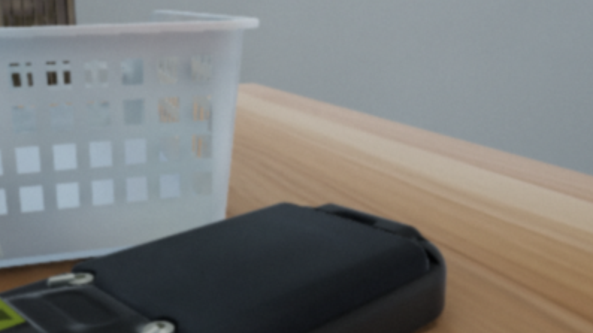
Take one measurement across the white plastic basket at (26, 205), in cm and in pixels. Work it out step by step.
Real size ≈ 8.7 cm
Edges: (77, 25), (83, 258)
Size in pixels = √((83 - 77)² + (258 - 25)²) = 233 px
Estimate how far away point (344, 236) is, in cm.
20.0
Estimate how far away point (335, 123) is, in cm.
50.1
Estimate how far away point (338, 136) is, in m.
0.454
